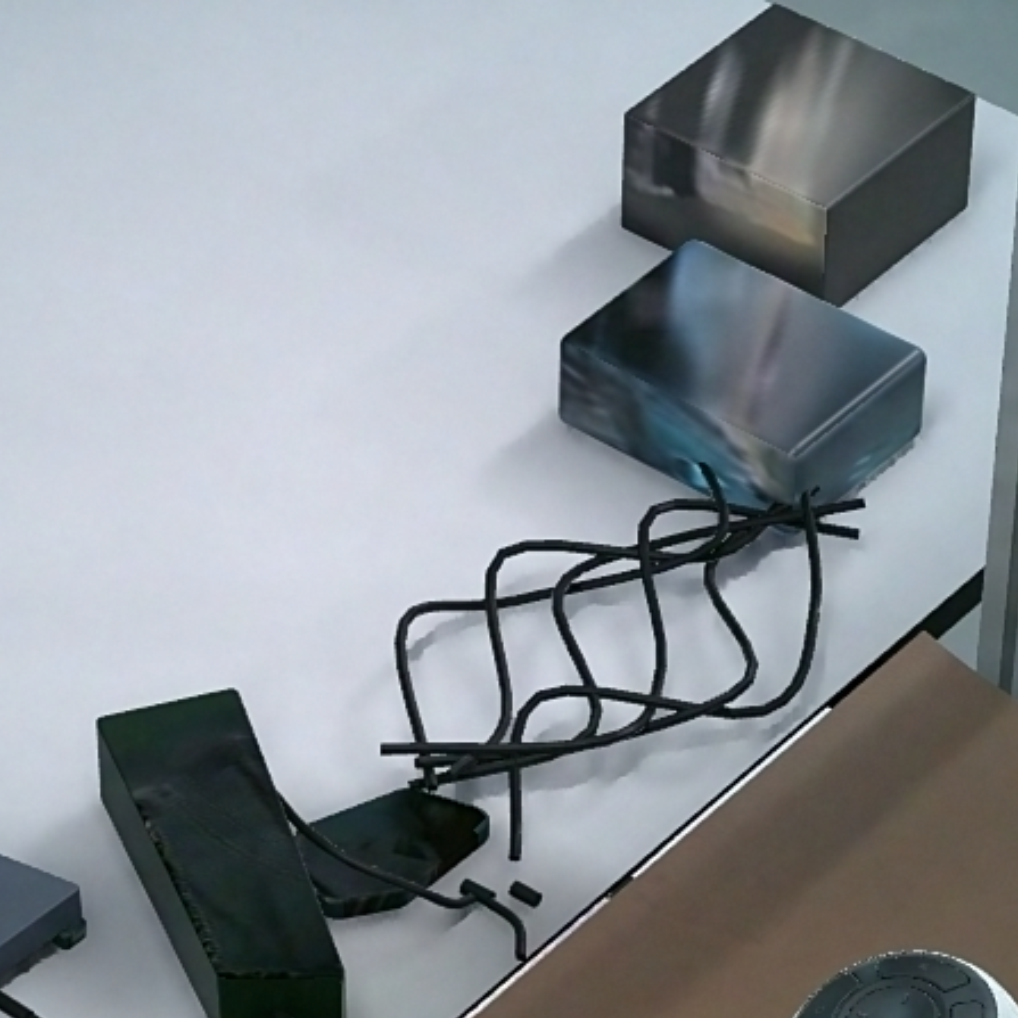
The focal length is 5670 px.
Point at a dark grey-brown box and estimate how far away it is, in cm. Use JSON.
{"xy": [855, 137], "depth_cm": 309.3}
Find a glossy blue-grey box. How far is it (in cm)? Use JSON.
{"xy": [684, 354], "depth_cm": 298.0}
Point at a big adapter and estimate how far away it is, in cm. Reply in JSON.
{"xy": [253, 994], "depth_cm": 264.2}
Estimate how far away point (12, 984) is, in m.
2.708
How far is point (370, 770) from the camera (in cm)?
282.2
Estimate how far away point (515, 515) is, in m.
2.974
